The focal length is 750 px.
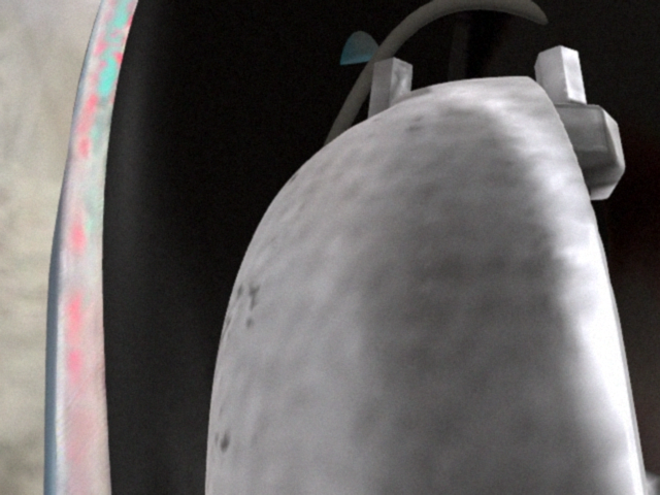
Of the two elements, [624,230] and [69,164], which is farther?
[624,230]

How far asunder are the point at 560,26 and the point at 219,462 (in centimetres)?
34.4

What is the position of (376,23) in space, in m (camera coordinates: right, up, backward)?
(0.028, 0.135, -0.452)

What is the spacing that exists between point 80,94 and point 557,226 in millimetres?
199

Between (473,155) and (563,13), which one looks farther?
(563,13)

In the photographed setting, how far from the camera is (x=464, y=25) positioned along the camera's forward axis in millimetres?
414

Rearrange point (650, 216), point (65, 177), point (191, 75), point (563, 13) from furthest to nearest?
point (191, 75) > point (563, 13) > point (650, 216) > point (65, 177)

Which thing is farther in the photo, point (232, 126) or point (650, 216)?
point (232, 126)

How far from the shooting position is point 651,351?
332 millimetres

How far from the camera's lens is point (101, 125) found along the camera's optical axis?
231 millimetres

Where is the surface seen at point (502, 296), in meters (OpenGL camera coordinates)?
(0.015, -0.004, -0.064)

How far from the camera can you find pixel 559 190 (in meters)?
0.070

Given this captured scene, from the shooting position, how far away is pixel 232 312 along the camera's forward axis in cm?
8.1

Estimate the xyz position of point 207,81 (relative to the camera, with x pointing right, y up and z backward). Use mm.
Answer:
(-65, 88, -399)

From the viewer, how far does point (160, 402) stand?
35.1cm

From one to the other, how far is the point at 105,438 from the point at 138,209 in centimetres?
17.6

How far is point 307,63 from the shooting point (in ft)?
1.480

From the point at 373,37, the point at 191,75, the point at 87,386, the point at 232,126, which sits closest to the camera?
the point at 87,386

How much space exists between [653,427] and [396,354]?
0.994ft

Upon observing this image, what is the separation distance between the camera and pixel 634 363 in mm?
342

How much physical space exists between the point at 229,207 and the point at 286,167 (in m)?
0.056

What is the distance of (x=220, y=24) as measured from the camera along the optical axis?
0.395m
